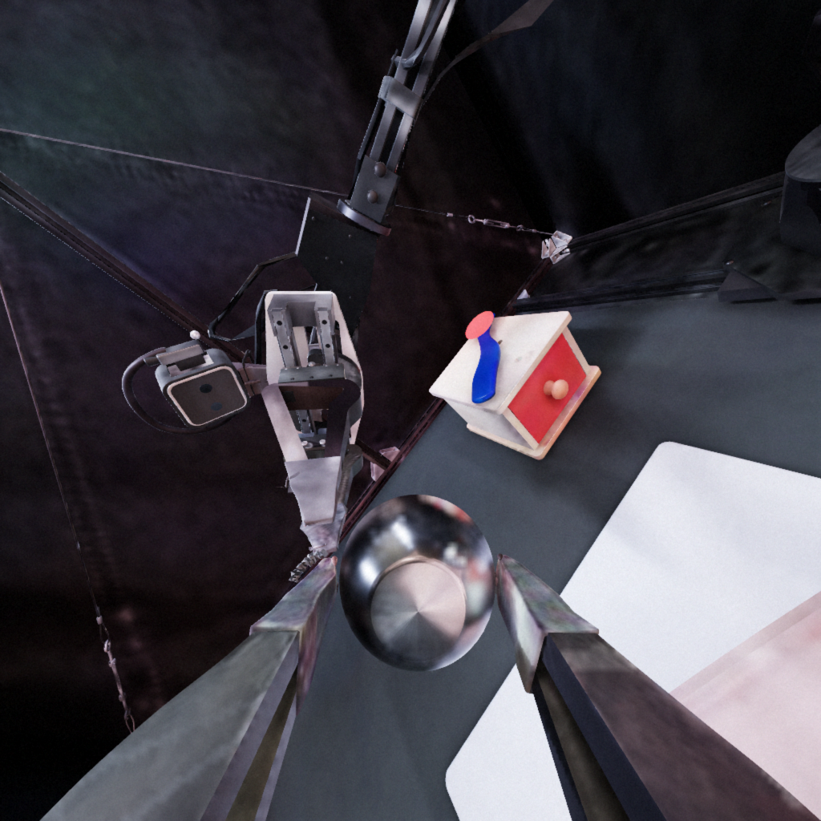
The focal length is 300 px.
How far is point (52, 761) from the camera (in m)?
0.41
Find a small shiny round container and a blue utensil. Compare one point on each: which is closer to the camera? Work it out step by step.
Small shiny round container: at (430, 595), depth ≈ 7.8 cm
Blue utensil: at (485, 377), depth ≈ 34.9 cm
Depths: 7.8 < 34.9
Closer: small shiny round container
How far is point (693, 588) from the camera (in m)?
0.22
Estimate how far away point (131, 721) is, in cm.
47.5
